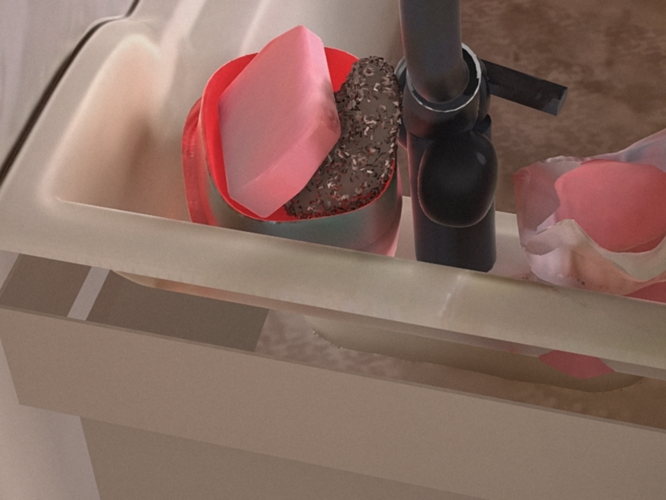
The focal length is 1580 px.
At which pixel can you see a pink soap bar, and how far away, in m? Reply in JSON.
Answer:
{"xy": [259, 112], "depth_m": 0.708}

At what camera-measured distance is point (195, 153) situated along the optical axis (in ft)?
2.419

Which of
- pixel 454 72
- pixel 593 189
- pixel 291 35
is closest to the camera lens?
pixel 454 72

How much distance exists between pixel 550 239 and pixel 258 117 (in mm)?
149

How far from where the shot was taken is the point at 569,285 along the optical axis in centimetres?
64.7

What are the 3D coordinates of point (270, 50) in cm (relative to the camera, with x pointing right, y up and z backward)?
(-2.9, 9.2, -72.5)

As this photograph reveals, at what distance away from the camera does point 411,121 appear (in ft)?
2.243

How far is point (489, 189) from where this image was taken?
68.1 centimetres

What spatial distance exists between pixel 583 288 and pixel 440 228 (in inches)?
3.43

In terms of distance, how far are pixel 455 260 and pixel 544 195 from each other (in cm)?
6.6

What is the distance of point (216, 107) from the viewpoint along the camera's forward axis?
0.750 m

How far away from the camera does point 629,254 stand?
622 millimetres

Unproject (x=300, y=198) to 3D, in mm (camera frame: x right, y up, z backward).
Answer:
(-14, 23, -700)

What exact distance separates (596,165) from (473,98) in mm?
67

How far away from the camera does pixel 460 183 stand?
67.3 centimetres

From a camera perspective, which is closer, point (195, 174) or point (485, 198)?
point (485, 198)

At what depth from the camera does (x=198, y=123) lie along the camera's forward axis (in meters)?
0.742

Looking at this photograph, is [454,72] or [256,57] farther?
[256,57]
